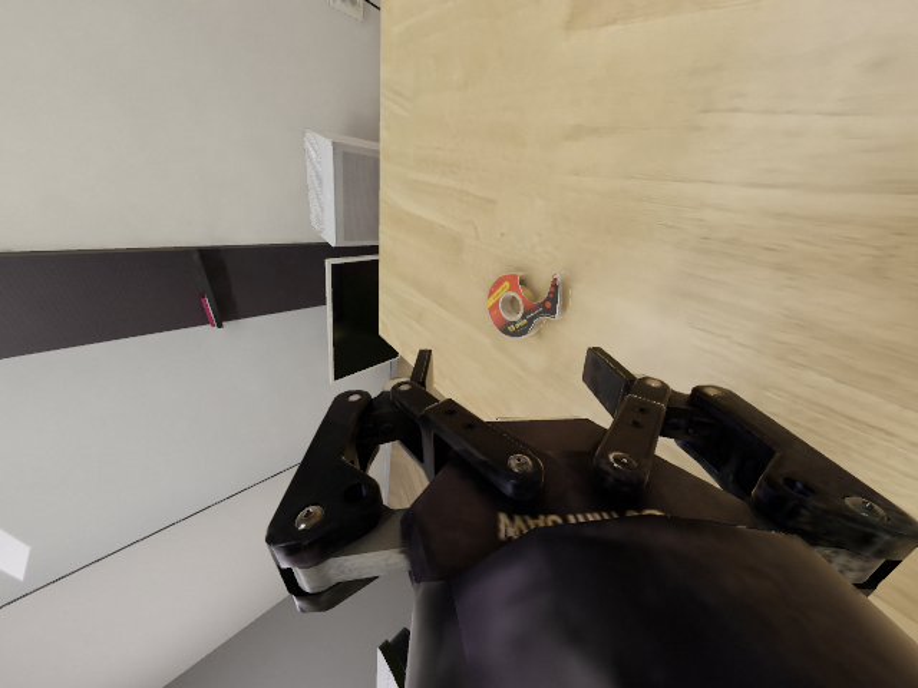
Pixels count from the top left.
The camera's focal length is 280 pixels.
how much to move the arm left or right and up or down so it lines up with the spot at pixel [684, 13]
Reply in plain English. Needs 96 mm to the right and 179 mm up to point at the spot at pixel [684, 13].
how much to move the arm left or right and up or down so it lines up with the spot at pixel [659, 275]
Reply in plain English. Needs 110 mm to the right and 40 mm up to point at the spot at pixel [659, 275].
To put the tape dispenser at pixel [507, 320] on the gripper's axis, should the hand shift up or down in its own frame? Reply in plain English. To aim directly at the tape dispenser at pixel [507, 320], the end effector must shift, in its own frame, down.
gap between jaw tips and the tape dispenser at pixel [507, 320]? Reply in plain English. I'd put it at 118 mm.
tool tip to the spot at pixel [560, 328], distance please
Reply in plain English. Approximately 112 mm.
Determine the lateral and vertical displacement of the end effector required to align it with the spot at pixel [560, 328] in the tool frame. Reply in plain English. Aligning the claw with the spot at pixel [560, 328] in the gripper's frame takes 66 mm to the right and 16 mm down.
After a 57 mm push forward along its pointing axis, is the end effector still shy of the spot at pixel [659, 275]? no
